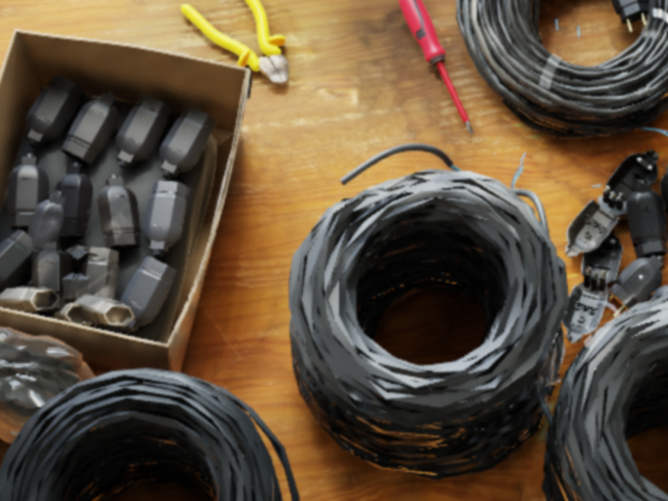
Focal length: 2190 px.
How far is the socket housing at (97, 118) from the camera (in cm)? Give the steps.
Physical span ≈ 8.9 cm
Endpoints: (75, 159), (112, 92)
Span in pixels = √((112 − 75)² + (159 − 92)²) = 77 px
Distance from the camera = focal length × physical span ÷ span in pixels = 2190 × 8.9 ÷ 77 = 253.1 cm
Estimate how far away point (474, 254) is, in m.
2.444
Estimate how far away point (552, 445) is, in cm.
233.2
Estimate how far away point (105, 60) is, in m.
2.538
